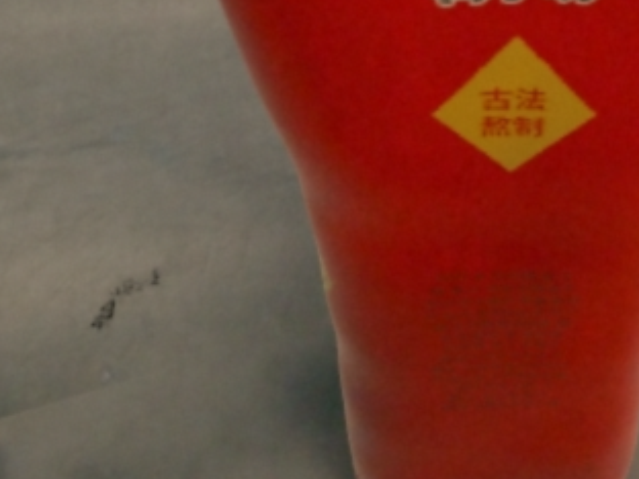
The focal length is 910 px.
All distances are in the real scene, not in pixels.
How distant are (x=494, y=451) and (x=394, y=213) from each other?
0.232ft

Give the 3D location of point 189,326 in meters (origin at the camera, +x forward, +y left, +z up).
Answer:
(0.246, 0.032, -0.022)

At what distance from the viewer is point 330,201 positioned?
0.11 m

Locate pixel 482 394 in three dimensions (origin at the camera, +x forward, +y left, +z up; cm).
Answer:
(14.2, -2.6, -2.4)

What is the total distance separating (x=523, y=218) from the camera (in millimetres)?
103

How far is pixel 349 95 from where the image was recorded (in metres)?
0.09

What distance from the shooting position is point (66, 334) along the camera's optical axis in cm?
25.0

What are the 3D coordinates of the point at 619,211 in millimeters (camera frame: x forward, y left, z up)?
(100, -34, 3)

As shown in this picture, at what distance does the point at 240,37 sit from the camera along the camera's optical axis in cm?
8.9

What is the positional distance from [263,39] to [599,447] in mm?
105

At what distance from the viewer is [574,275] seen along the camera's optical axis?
113mm

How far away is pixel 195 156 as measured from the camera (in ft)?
0.92

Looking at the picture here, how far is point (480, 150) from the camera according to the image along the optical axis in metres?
0.09

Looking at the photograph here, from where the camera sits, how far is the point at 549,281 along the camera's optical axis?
0.11 m
